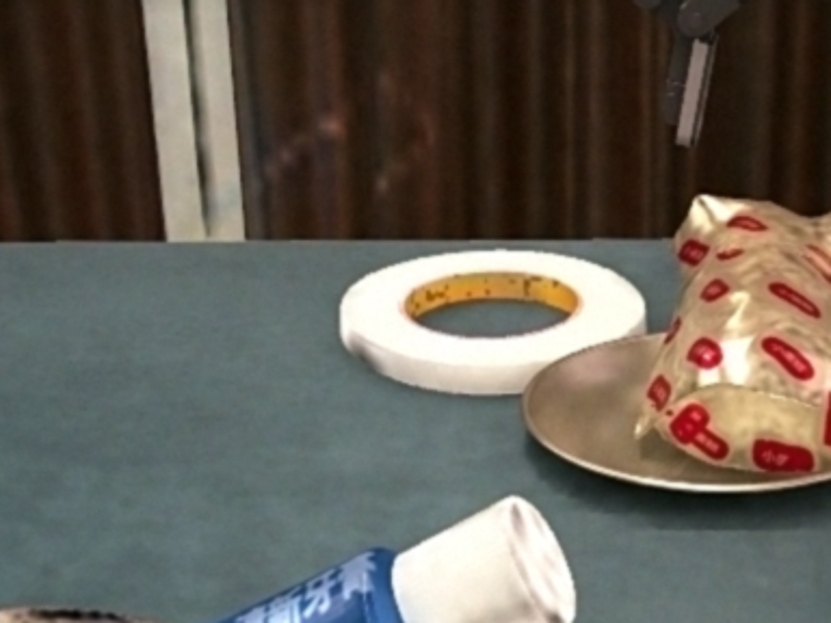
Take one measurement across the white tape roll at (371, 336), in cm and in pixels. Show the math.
Actual span ≈ 12.0 cm
Opposite edges: (339, 322), (644, 322)
Span in pixels = 644 − 339 = 305 px
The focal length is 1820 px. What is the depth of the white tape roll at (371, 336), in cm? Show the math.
Depth = focal length × actual span / span in pixels = 1820 × 12.0 / 305 = 71.6 cm
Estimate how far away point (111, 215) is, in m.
0.942
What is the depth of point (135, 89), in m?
0.924
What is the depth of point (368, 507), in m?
0.599
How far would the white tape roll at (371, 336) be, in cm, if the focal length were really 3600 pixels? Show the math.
Depth = focal length × actual span / span in pixels = 3600 × 12.0 / 305 = 141.6 cm
